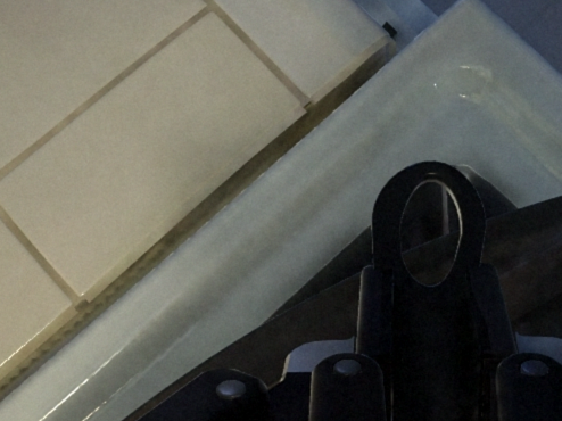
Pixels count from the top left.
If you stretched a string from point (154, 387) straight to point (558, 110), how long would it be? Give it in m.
0.176
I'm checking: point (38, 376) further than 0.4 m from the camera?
No
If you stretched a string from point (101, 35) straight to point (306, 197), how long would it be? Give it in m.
0.106
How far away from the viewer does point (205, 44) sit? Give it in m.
0.336
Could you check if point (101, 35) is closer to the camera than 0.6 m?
Yes
